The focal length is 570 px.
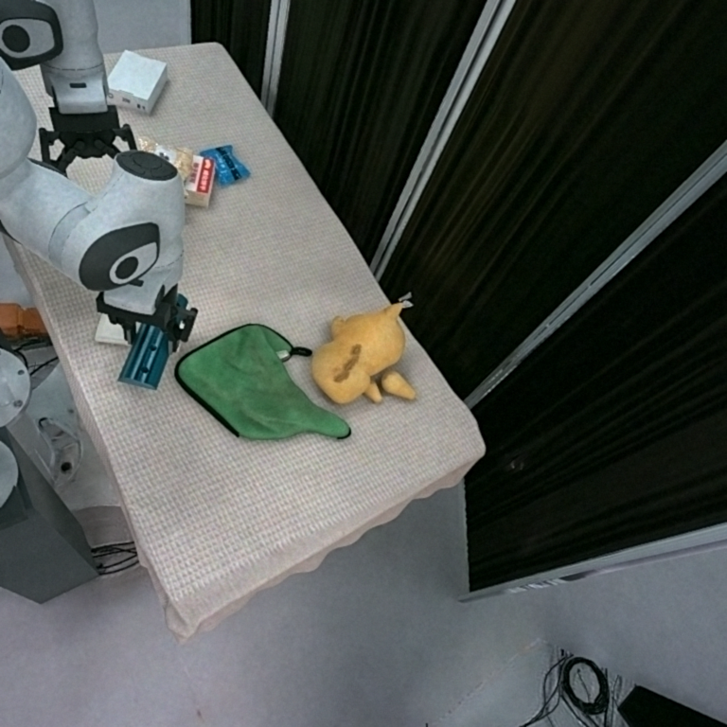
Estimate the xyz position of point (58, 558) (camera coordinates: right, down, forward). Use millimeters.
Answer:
(-608, 389, 1135)

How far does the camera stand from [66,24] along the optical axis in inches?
30.13

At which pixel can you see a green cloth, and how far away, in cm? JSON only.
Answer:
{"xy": [243, 381], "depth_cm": 100.0}

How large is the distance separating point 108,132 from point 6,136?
20.78 inches

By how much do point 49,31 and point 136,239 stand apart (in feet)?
1.109

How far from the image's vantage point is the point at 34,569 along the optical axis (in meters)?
1.115

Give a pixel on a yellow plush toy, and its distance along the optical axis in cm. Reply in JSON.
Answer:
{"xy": [352, 345], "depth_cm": 101.2}

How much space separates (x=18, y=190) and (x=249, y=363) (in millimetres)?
466

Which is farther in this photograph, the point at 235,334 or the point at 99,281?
the point at 235,334

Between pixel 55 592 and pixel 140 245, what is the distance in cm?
108.4

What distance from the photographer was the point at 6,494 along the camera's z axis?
0.809m

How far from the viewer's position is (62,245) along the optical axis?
63.1cm

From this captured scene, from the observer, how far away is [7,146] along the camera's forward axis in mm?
446

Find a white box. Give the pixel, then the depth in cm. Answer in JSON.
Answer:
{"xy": [138, 89], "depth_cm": 122.5}

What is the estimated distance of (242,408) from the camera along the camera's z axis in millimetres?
973

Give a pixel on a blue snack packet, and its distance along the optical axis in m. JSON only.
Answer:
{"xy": [234, 169], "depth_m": 1.221}

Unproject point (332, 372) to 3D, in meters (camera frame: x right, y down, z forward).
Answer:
(-0.054, 0.016, 0.997)

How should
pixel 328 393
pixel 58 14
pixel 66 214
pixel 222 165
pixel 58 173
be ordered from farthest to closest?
pixel 222 165 > pixel 328 393 > pixel 58 14 > pixel 58 173 > pixel 66 214

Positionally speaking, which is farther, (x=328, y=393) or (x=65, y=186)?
(x=328, y=393)

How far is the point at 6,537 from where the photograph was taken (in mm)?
892

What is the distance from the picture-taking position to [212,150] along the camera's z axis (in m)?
1.243

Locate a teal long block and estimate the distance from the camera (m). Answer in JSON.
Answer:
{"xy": [153, 358], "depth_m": 0.907}
